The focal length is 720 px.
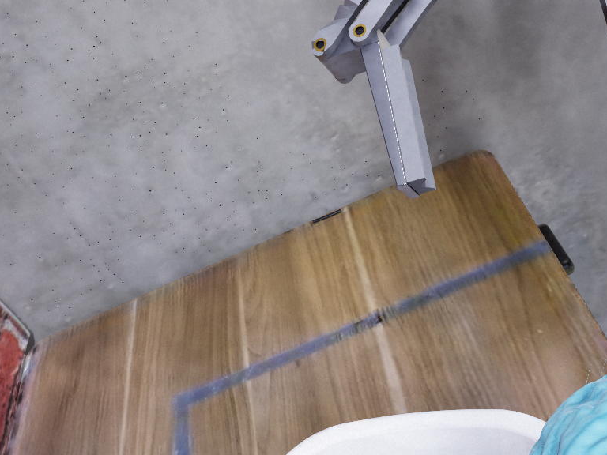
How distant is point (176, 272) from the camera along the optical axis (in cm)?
107.3

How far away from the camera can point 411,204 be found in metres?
0.98

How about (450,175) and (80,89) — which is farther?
(450,175)

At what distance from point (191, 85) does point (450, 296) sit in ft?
1.33

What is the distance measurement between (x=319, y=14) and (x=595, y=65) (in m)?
0.38

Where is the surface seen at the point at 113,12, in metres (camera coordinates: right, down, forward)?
(-0.216, -0.245, 0.832)

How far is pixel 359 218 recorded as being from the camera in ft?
3.29

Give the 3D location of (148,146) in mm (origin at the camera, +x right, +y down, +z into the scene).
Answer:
(-200, -104, 941)

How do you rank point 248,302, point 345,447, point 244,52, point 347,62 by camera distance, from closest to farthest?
1. point 347,62
2. point 345,447
3. point 244,52
4. point 248,302

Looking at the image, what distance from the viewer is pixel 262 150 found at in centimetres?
96.5

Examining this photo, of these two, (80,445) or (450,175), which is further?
(450,175)

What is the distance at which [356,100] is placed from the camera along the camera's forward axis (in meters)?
0.94

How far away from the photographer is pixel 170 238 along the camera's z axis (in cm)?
103.4

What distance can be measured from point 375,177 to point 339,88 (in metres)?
0.15

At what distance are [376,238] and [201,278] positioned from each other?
271 mm

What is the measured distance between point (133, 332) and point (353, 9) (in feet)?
2.65

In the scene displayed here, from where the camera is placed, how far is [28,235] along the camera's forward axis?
1.00 meters

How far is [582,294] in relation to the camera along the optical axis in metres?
1.21

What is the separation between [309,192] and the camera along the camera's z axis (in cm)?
101.5

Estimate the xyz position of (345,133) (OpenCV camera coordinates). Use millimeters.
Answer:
(57, -125, 965)

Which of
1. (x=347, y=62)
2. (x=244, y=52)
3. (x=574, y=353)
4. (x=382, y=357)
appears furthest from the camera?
(x=244, y=52)

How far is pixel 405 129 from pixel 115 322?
85.5cm

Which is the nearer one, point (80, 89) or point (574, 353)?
point (574, 353)
